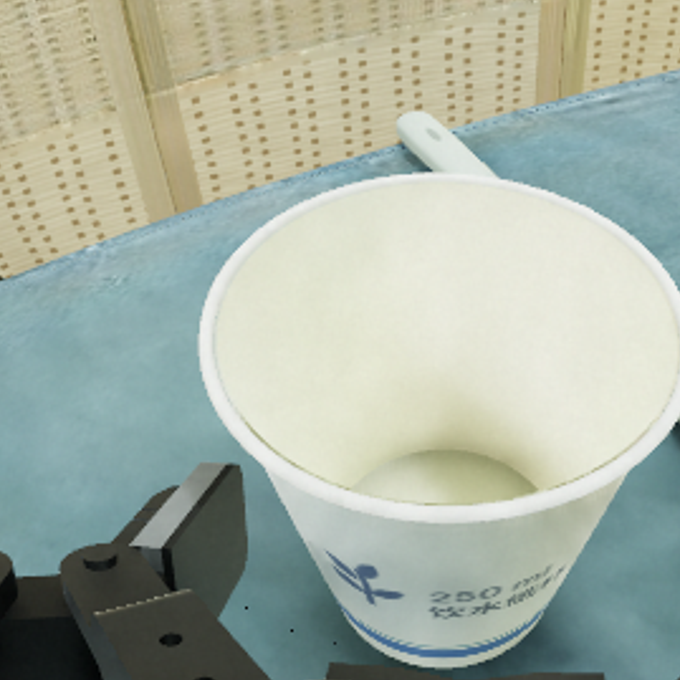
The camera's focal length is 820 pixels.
Could you check if the surface at (544, 516) is closer to the camera than 20 cm?
a: No b: Yes
Answer: b
Could you check if the white paper cup at pixel (486, 342) is closer to the camera than 7.7 cm?
a: No b: Yes
Answer: a
Could you check if the surface at (658, 587) is closer to the camera than 11 cm?
a: Yes b: No
Answer: b
Could you check if the surface at (173, 643) is closer to the camera than 20 cm?
a: No b: Yes
Answer: b
Could you check if the surface at (18, 519) is closer to the camera than 50 cm?
a: Yes b: No
Answer: a
Could you check if the surface at (635, 390) is closer to the camera than 20 cm?
a: Yes b: No
Answer: a
From the camera, how far is the surface at (175, 370)?
a: 23.6 cm b: 49.3 cm c: 11.3 cm d: 5.4 cm
Answer: a
i need the depth for the surface at (668, 494)
a: 38.4 cm b: 19.1 cm c: 54.3 cm d: 27.1 cm
Answer: b
